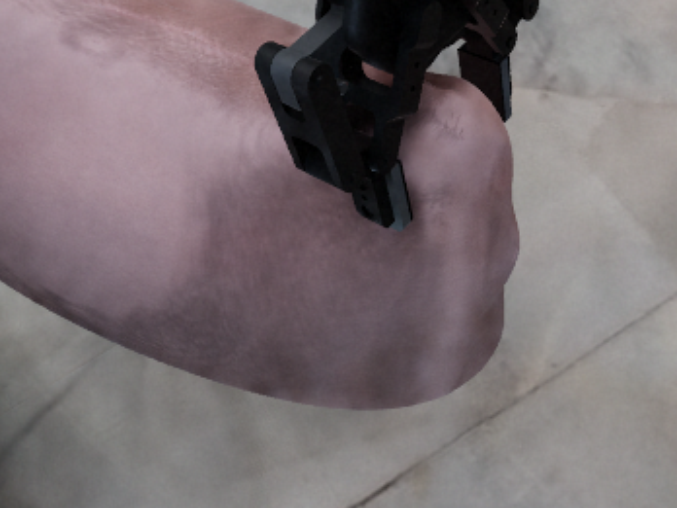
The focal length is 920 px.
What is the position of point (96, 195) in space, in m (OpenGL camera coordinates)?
(-0.116, 0.029, -0.477)

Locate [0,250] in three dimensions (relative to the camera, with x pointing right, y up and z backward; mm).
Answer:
(-183, 3, -551)

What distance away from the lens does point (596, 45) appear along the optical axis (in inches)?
38.19

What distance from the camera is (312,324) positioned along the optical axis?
1.537 ft

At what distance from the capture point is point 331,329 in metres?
0.469

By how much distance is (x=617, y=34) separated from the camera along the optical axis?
97.3cm

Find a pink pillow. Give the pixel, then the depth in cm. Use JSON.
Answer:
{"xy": [139, 117], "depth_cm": 43.8}

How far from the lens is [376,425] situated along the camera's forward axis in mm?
841

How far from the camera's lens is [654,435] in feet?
2.636

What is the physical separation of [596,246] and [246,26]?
54.9 centimetres

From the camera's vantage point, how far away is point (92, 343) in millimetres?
905

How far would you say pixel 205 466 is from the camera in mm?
847

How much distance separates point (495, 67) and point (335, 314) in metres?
0.147
